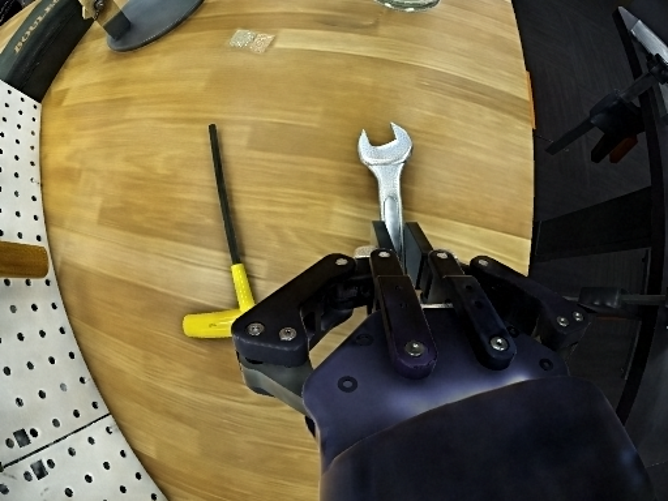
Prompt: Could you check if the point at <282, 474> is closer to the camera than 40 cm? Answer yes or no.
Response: Yes

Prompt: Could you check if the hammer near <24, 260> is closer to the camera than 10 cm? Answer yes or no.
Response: No

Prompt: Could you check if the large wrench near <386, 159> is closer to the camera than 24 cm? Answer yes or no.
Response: Yes

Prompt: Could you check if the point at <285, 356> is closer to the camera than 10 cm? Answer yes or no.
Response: Yes

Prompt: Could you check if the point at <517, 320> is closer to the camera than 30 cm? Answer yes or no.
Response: Yes

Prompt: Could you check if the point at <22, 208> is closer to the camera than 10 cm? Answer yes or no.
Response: No

